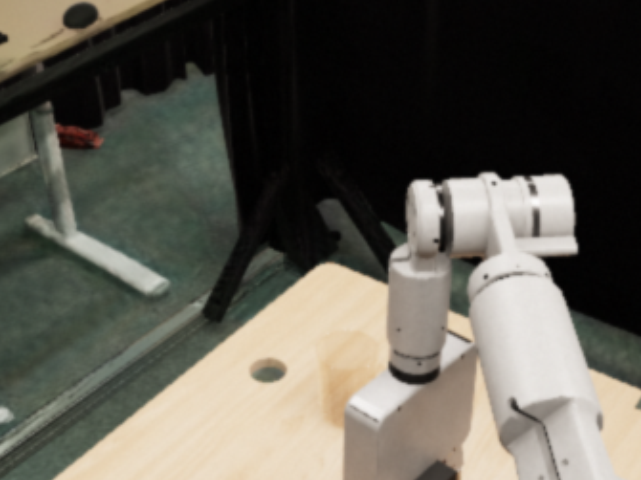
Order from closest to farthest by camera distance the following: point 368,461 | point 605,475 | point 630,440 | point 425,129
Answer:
point 605,475 < point 368,461 < point 630,440 < point 425,129

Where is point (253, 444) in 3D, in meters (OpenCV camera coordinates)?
(-0.082, 0.250, 1.419)

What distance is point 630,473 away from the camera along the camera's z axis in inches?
54.51

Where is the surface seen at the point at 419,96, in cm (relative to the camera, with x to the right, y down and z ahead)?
(23.5, -34.2, 276.8)

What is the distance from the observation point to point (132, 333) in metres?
2.613

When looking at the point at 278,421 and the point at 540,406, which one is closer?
the point at 540,406

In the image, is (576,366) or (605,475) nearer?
(605,475)

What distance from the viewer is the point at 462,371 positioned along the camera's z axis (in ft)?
3.639

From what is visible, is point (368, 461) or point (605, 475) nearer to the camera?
point (605, 475)

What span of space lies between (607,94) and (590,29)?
143mm

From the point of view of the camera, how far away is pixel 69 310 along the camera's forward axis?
8.801ft

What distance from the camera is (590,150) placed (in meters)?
2.504

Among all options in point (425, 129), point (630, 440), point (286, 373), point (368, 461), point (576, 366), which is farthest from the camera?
point (425, 129)

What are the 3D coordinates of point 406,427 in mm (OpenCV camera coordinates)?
(77, 169, 1062)

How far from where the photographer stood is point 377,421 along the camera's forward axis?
3.356 ft

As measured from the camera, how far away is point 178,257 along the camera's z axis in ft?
9.402

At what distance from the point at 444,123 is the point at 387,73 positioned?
0.689 feet

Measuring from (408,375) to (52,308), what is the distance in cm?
178.5

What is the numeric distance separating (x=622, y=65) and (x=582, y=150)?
0.216 m

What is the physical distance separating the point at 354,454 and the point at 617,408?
533 millimetres

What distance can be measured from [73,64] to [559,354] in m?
1.462

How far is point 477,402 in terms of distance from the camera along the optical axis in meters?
1.482

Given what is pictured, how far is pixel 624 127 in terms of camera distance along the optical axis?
7.955 feet
